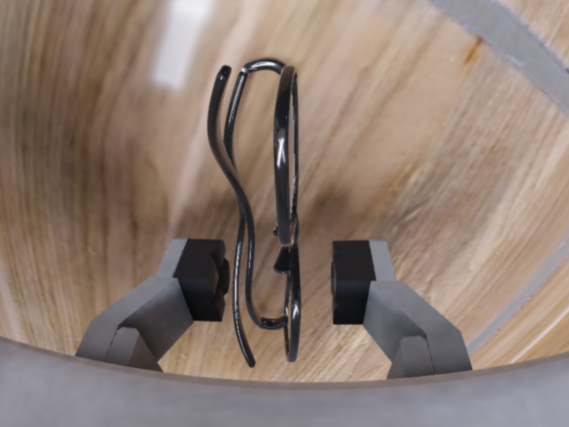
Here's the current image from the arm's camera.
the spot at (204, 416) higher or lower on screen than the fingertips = lower
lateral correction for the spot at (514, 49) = right
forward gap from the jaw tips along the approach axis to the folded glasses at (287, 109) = 13 mm
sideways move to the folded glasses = 3 mm right
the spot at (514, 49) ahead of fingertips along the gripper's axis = 63 mm
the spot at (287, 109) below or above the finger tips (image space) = above
